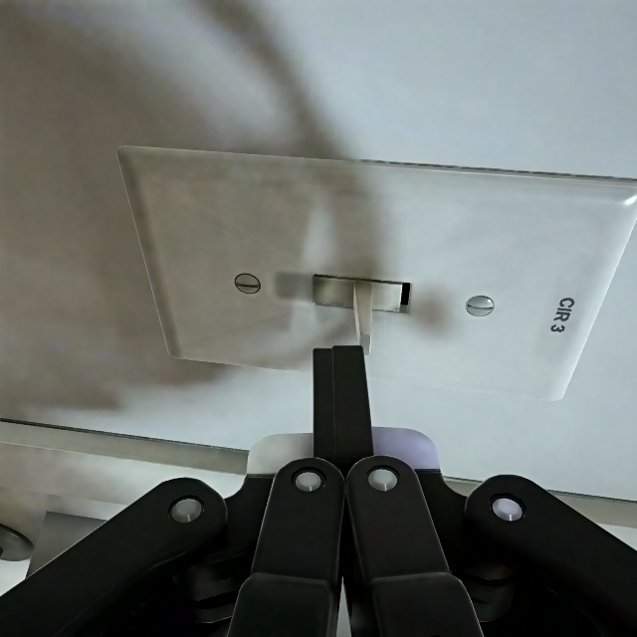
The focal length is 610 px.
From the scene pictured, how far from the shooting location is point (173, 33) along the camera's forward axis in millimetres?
121

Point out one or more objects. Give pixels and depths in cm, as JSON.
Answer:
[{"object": "light switch toggle", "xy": [362, 302], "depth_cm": 14.5}]

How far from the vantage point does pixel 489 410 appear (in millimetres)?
183

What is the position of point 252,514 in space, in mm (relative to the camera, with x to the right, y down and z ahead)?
(-11, 32, 98)

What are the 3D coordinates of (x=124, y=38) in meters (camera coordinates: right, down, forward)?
(-0.039, -0.057, 0.123)

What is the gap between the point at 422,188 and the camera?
0.131 metres

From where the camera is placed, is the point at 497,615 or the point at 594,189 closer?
the point at 497,615

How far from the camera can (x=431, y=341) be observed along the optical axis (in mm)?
161

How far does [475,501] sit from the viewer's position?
0.093m

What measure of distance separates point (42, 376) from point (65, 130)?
100 mm

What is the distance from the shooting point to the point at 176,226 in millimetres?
148

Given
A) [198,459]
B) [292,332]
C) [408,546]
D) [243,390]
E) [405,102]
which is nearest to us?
[408,546]

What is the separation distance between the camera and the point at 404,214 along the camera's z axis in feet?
0.445

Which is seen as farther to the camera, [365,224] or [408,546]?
[365,224]

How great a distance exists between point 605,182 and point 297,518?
92 millimetres

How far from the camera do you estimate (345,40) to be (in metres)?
0.117

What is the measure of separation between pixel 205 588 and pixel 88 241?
103 millimetres

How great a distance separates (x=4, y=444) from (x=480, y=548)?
194 mm
